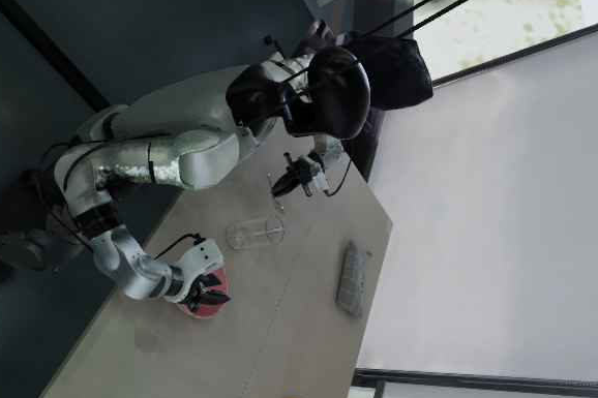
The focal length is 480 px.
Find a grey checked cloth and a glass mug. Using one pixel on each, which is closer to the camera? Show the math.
Grey checked cloth: pixel (356, 262), depth ≈ 149.1 cm
Glass mug: pixel (270, 233), depth ≈ 114.0 cm
Compare the depths: 114.0 < 149.1
Answer: glass mug
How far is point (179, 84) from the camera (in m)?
0.91
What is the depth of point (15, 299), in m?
1.49
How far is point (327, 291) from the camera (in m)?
1.41
